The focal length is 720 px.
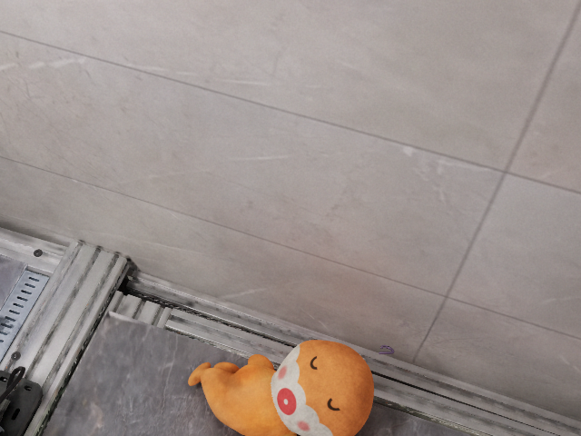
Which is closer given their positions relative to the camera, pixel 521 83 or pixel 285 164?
pixel 521 83

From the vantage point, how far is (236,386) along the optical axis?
908mm

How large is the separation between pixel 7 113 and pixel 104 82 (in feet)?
0.617

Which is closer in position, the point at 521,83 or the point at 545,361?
the point at 521,83

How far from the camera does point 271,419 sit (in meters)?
0.873

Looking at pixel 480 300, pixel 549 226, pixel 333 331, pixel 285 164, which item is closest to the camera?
pixel 549 226

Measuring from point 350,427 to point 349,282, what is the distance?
176 millimetres

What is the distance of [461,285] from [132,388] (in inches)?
17.95

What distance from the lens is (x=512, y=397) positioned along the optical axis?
1.006m

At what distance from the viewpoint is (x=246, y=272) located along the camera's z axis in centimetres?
97.2

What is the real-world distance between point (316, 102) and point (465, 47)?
0.495ft

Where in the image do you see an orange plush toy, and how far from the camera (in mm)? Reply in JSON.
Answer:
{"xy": [260, 399], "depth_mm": 881}

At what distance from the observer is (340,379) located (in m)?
0.863

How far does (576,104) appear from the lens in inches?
21.05

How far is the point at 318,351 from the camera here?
0.889 meters

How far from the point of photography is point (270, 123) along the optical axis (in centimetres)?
67.8

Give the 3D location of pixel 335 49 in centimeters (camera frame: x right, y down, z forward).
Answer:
(3.6, -13.4, 57.1)

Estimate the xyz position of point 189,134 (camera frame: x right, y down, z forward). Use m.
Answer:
(-0.105, -0.086, 0.741)
